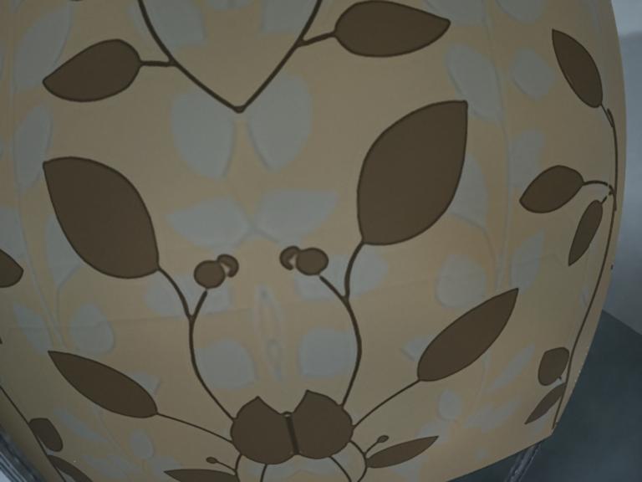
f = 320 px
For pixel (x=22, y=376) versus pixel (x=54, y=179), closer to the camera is pixel (x=54, y=179).
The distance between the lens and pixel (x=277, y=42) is 225 mm.
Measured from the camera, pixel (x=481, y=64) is 248 mm away.
